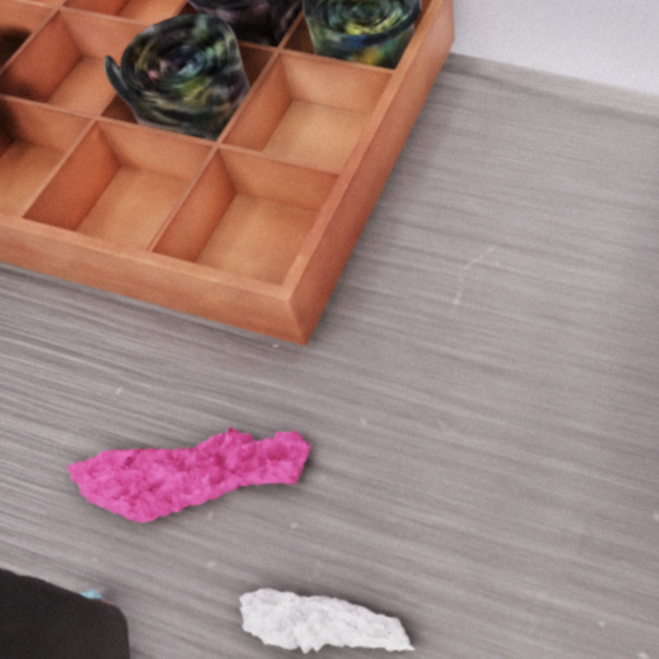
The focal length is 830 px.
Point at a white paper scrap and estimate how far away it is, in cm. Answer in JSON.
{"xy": [314, 616], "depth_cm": 36.5}
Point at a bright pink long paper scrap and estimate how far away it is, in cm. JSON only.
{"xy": [139, 482], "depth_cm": 41.2}
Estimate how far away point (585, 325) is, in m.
0.461
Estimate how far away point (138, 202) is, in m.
0.523
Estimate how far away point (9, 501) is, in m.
0.423
